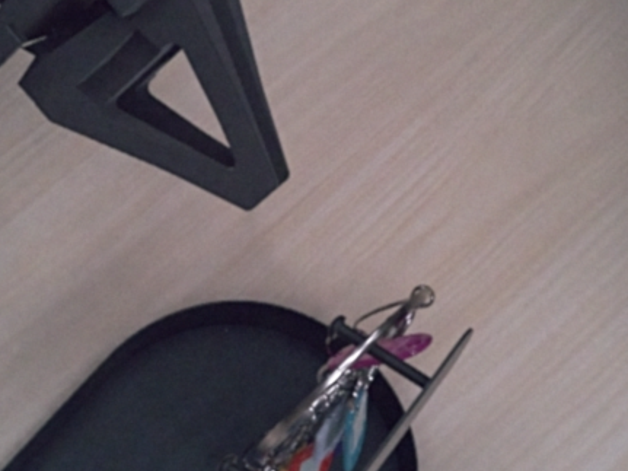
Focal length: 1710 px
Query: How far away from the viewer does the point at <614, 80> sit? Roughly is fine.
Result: 86 centimetres.
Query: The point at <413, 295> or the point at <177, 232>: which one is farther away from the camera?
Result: The point at <177, 232>.
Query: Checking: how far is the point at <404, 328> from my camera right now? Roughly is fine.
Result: 65 centimetres.
